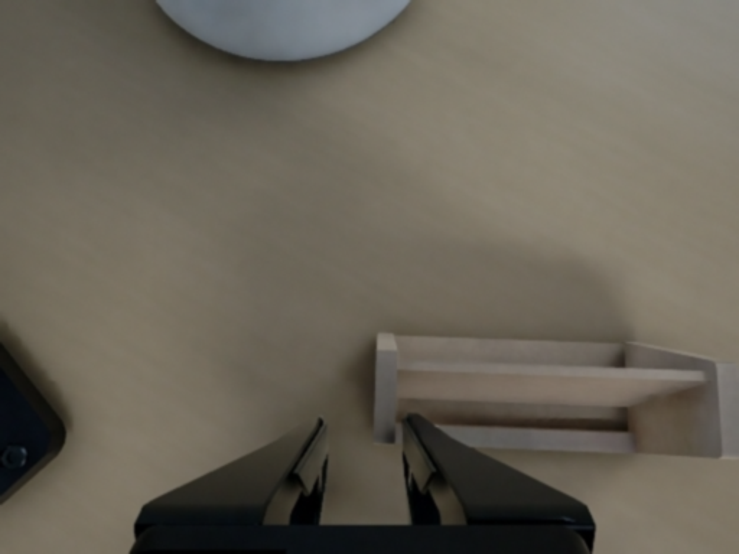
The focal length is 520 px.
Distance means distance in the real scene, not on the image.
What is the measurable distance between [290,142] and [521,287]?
0.12m

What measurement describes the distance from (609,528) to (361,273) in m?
0.14

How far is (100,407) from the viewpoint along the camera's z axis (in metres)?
0.21

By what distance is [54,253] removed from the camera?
222 millimetres

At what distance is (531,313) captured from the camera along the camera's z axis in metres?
0.21

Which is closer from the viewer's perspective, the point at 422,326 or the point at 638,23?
the point at 422,326

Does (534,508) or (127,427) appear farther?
(127,427)

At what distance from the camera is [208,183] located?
22.6 cm

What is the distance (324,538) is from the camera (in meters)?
0.08

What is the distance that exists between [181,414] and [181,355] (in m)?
0.02

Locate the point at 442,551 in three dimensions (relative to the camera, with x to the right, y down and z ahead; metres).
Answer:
(0.011, 0.040, 0.076)

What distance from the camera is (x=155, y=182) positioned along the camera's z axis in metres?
0.23

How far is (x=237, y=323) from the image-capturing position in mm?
216

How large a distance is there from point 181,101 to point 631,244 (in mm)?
203

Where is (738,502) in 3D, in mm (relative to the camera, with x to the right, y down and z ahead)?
(142, 87, 202)

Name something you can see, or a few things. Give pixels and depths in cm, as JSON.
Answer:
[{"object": "card holder", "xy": [432, 375], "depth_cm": 16.2}]

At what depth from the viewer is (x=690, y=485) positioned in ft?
0.67

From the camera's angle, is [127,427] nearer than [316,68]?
Yes
